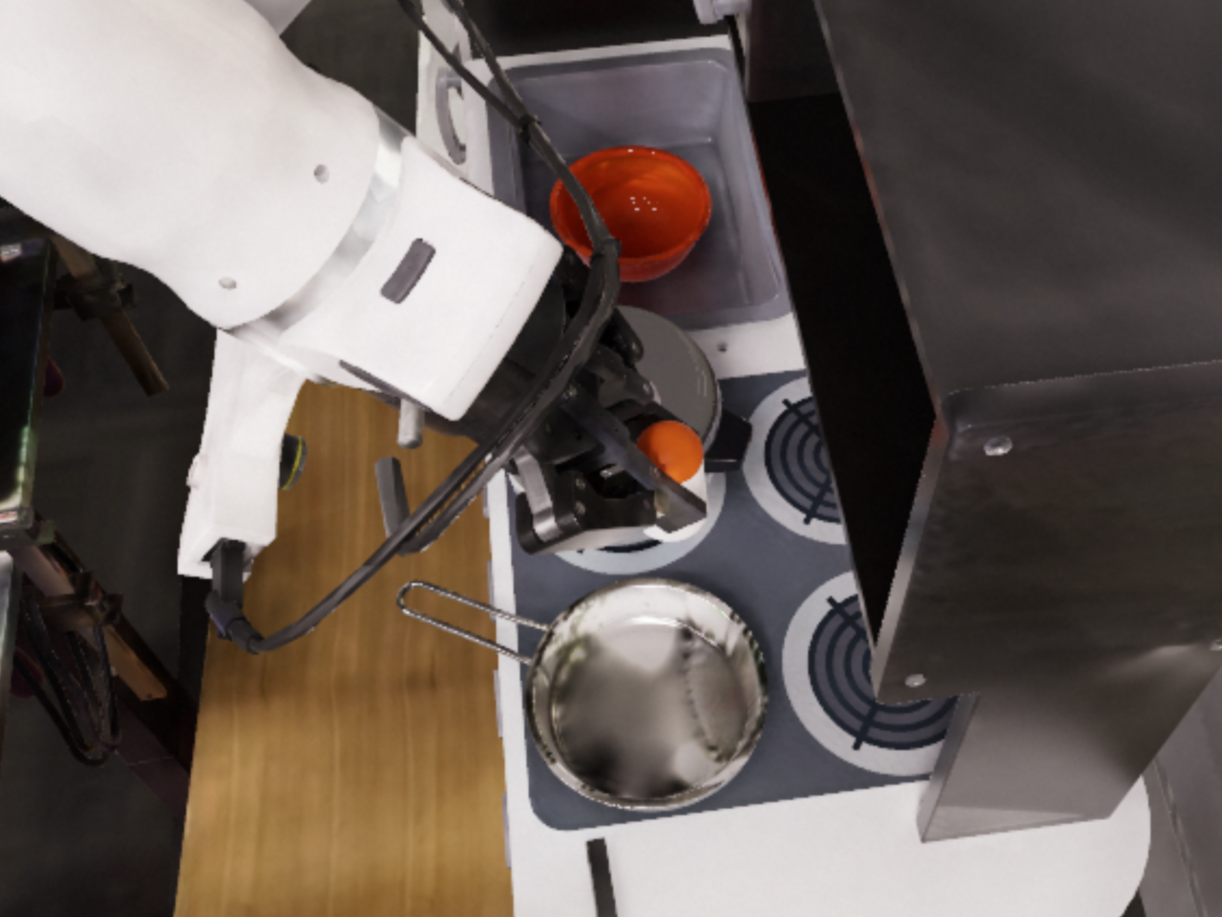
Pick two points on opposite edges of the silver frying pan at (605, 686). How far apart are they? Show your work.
True size ≈ 10.4 cm
Opposite edges: (582, 596), (582, 795)
Apparent size = 795 − 596 = 199 px
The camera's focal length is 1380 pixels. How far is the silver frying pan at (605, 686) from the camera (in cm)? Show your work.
Depth = focal length × true size / apparent size = 1380 × 10.4 / 199 = 72.1 cm
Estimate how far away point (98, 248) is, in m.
0.396
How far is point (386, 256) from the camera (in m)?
0.419
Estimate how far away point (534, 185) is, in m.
1.028
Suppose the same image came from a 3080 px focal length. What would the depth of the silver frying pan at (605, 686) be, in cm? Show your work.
Depth = focal length × true size / apparent size = 3080 × 10.4 / 199 = 161.0 cm
